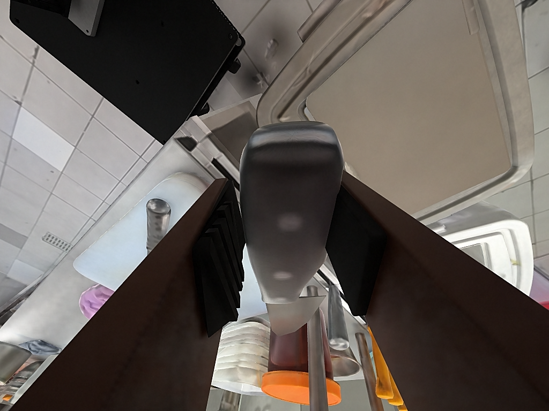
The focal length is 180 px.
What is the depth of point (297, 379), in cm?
29.4
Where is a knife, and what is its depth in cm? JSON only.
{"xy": [277, 166], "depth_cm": 3.9}
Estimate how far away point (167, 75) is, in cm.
58.1
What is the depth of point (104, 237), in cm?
31.6
